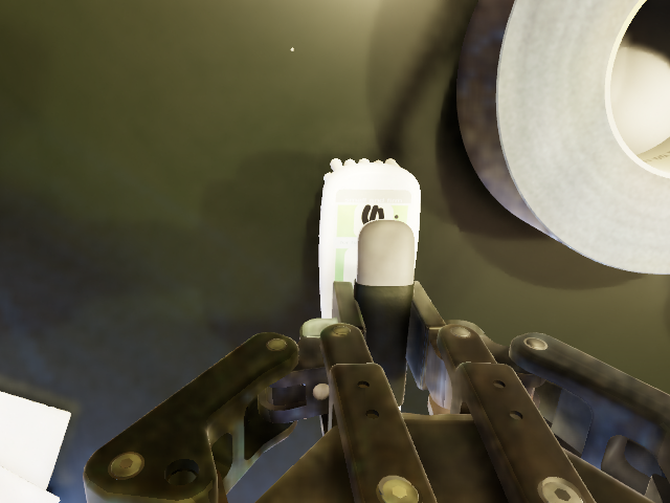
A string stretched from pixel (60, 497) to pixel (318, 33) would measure 30.6 cm.
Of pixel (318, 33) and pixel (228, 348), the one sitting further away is pixel (228, 348).
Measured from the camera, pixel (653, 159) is 21.2 cm away.
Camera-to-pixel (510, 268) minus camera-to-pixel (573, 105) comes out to 7.3 cm.
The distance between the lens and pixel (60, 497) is 27.7 cm.
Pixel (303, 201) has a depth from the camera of 22.6 cm.
